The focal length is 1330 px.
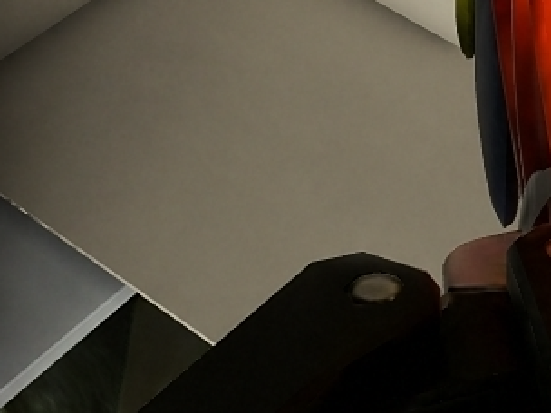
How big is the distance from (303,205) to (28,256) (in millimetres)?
103

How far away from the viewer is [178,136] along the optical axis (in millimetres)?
525

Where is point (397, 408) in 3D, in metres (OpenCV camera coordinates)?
(0.010, 0.017, 0.112)

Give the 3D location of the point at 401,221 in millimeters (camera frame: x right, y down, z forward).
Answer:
(47, 6, 499)

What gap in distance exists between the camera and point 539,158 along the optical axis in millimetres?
142

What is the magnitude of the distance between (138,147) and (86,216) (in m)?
0.040

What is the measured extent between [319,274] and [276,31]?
45.5 cm

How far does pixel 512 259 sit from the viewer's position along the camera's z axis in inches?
4.82

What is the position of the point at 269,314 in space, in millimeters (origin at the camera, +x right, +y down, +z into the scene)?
(-1, 9, 117)

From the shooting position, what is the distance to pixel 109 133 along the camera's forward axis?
0.525 metres

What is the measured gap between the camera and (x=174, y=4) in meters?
0.579

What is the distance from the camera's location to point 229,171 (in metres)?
0.514

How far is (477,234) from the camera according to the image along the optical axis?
19.53 inches

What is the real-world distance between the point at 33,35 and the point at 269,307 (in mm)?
459

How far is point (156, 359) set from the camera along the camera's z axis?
1.027m

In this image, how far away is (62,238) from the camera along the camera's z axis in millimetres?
489

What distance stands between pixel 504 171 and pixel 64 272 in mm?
331
